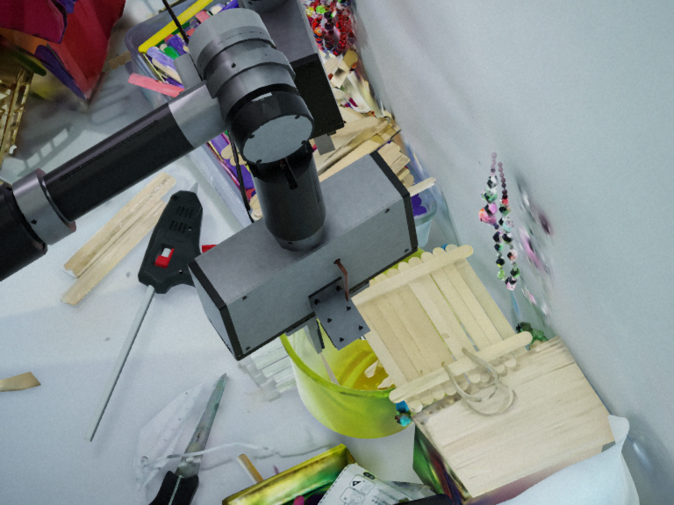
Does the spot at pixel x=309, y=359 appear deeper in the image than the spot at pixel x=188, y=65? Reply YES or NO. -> YES
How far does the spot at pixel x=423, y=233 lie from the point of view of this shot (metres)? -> 1.78
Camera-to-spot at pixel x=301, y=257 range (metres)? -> 1.47
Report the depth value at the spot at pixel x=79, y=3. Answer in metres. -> 1.84
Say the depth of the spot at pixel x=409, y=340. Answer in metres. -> 1.64
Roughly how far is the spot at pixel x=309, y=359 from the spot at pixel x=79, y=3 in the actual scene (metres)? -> 0.37
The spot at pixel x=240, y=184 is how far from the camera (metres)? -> 1.75
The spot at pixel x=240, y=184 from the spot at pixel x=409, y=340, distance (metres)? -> 0.21
